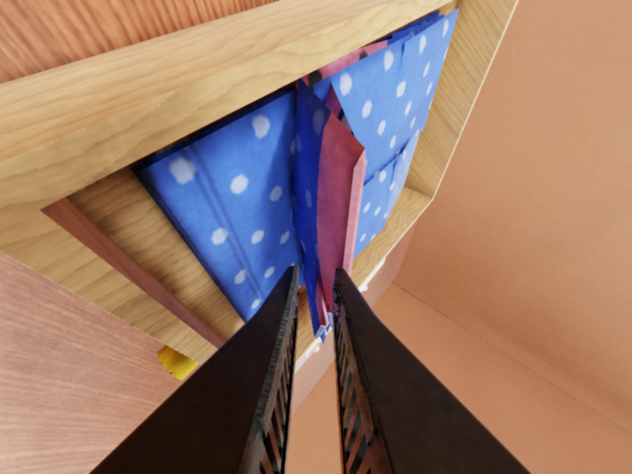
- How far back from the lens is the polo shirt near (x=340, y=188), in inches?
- 3.3 inches
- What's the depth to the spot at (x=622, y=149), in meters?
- 0.298 meters
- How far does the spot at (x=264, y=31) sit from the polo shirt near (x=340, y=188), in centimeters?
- 4.8 centimeters
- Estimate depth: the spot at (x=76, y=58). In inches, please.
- 2.4 inches
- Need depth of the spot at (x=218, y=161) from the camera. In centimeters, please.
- 9.2 centimeters
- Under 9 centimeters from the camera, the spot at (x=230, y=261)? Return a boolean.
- false
